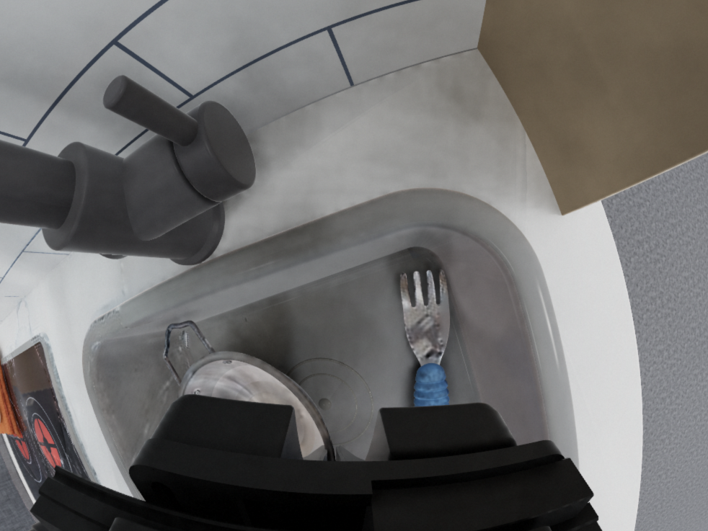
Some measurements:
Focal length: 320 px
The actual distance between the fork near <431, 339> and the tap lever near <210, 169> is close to 136 millimeters.
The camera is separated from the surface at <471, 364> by 161 millimeters.
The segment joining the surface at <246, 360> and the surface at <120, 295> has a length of 78 millimeters.
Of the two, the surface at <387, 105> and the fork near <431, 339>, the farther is the fork near <431, 339>.
